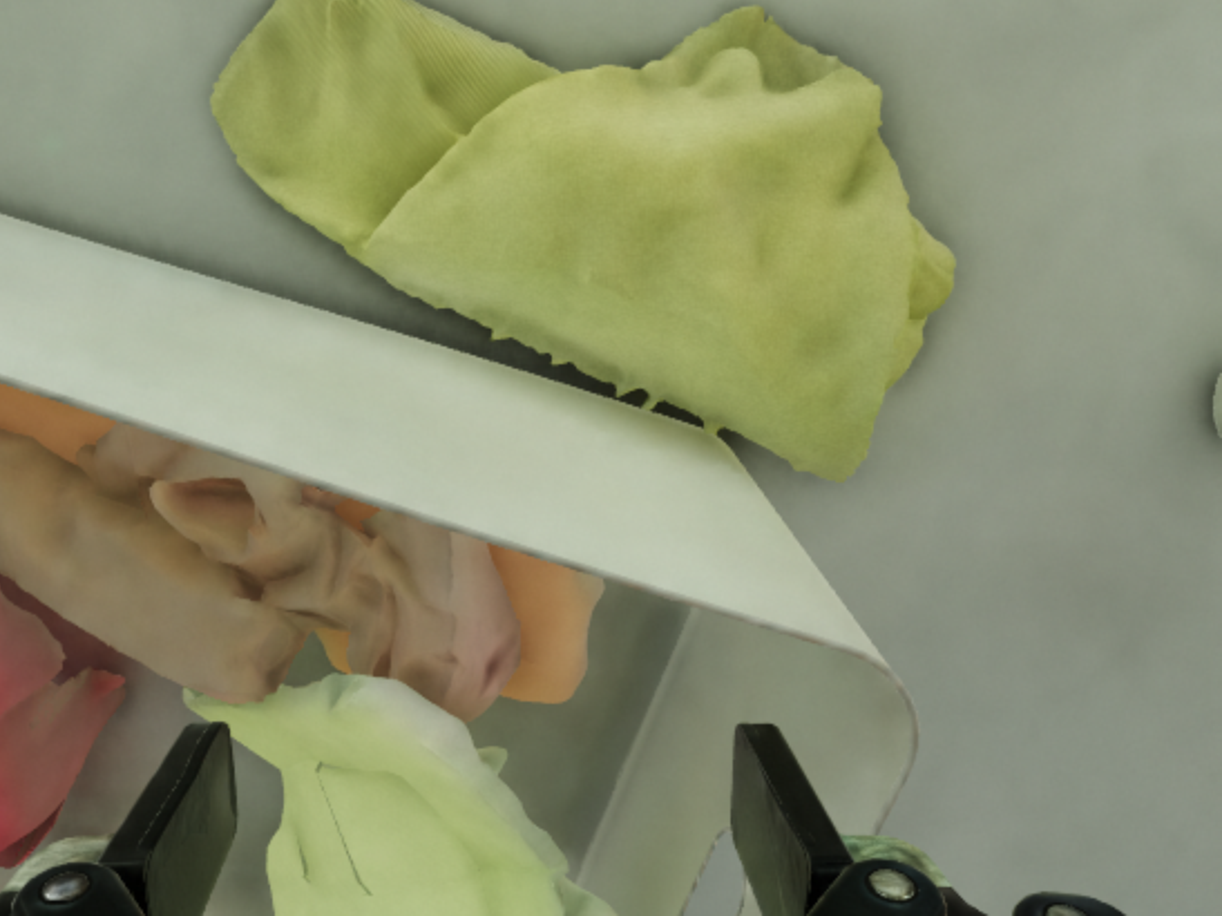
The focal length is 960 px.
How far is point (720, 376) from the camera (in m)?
0.31
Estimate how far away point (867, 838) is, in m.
0.13
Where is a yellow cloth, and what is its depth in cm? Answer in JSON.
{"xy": [622, 249], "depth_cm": 29.0}
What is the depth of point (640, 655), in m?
0.39
